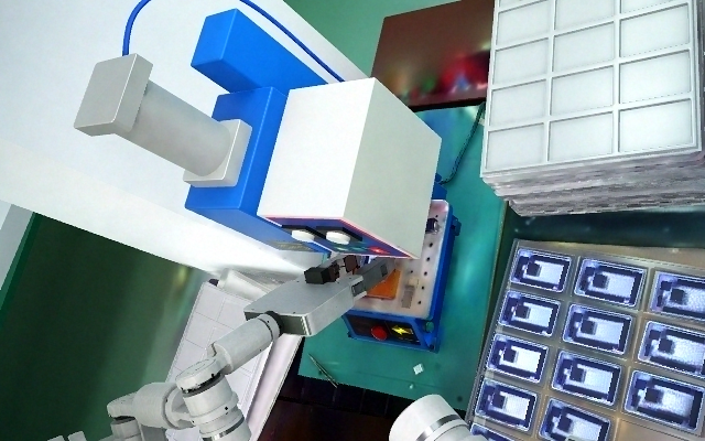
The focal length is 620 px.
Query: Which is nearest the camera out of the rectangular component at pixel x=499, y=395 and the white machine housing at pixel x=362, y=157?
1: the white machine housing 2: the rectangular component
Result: 1: the white machine housing
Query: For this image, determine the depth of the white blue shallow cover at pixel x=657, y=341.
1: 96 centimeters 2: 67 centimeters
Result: 1: 96 centimeters
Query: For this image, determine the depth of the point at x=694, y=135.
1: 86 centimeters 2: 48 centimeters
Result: 1: 86 centimeters
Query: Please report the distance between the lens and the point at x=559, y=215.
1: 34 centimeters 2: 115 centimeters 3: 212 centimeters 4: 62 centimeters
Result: 2: 115 centimeters
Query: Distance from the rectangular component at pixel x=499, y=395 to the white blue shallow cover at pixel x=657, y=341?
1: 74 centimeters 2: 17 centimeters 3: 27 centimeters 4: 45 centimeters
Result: 3: 27 centimeters
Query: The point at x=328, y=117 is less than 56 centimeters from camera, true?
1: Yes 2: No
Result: 2: No
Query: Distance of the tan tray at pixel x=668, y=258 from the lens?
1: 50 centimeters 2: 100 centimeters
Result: 2: 100 centimeters
